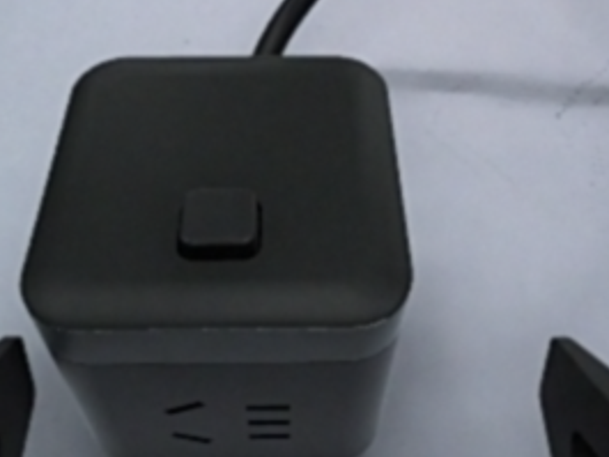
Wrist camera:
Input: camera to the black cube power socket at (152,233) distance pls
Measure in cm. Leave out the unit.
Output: 11.8
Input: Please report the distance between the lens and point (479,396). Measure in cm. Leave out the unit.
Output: 16.5
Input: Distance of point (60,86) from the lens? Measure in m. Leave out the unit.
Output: 0.220
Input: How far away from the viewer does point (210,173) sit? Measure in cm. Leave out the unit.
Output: 12.6
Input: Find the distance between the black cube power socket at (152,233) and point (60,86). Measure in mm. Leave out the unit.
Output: 121
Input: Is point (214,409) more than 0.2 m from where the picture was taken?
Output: no
